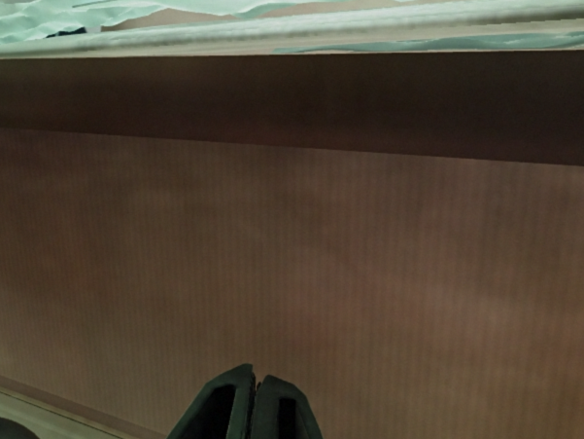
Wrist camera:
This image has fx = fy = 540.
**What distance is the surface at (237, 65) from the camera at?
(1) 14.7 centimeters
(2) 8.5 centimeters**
(2) 8.5 centimeters

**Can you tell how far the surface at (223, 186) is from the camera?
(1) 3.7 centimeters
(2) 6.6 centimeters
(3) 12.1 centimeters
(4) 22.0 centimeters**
(4) 22.0 centimeters

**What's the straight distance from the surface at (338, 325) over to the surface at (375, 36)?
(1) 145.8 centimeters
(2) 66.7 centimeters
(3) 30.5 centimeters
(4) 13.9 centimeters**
(4) 13.9 centimeters

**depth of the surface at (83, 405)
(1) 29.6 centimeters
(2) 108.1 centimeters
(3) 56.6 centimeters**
(1) 29.6 centimeters

